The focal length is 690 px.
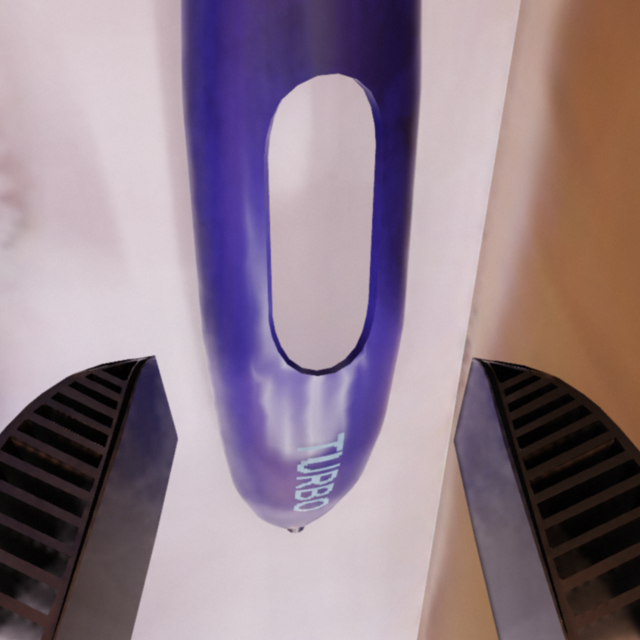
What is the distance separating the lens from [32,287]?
0.13 meters

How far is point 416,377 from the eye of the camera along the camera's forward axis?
0.536 feet

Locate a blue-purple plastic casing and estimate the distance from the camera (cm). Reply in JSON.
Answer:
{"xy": [268, 2], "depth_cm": 8.6}

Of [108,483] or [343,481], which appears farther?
[343,481]

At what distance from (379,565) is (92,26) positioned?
158 millimetres

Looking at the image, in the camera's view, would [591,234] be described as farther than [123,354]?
No

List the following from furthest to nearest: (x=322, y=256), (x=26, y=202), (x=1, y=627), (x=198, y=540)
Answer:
1. (x=198, y=540)
2. (x=322, y=256)
3. (x=26, y=202)
4. (x=1, y=627)

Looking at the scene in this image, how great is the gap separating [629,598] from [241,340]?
6.7 centimetres

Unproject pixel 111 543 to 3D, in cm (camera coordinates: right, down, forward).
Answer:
(-2.7, 2.9, 8.9)

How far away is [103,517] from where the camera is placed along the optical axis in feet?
0.28

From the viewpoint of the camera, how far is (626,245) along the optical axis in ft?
0.36

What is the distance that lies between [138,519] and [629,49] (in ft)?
0.33

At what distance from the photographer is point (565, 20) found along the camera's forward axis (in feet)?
0.38

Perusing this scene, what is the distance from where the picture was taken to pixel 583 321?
0.12 meters

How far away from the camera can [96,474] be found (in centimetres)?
8.7

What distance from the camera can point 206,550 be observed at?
0.580 ft

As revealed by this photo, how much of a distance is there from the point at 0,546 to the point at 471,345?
114 millimetres

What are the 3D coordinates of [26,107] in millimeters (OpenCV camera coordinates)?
(-47, -34, 109)
